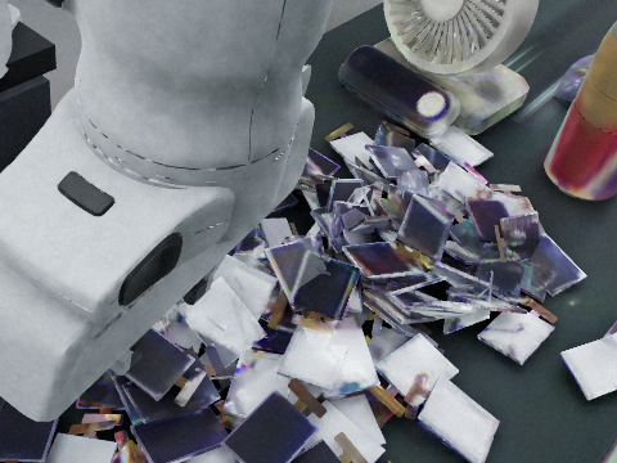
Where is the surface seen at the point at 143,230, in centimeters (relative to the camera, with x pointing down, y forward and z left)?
(0.0, 29.2, 5.9)

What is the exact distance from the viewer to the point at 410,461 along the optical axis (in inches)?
18.79

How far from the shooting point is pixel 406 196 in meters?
0.602

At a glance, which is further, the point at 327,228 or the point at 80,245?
the point at 327,228

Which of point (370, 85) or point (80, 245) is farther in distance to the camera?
point (370, 85)

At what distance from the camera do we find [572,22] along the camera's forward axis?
90.9cm

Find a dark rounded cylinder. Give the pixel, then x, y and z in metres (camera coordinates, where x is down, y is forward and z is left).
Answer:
(409,102), at (-0.110, 0.700, -0.086)

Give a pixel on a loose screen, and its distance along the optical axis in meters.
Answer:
[158, 371], 0.466 meters

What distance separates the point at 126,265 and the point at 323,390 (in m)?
0.220

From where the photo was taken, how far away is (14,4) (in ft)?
7.053

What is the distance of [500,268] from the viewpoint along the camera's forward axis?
57.7 cm

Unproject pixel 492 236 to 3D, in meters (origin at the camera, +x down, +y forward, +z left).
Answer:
(0.003, 0.600, -0.134)

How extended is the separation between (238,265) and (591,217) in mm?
315

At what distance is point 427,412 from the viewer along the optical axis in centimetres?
47.8

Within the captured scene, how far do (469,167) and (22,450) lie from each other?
397mm

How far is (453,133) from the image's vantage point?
70.4 centimetres

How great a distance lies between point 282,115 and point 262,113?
1.2 cm

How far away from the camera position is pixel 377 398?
1.579 ft

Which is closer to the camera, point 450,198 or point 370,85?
point 450,198
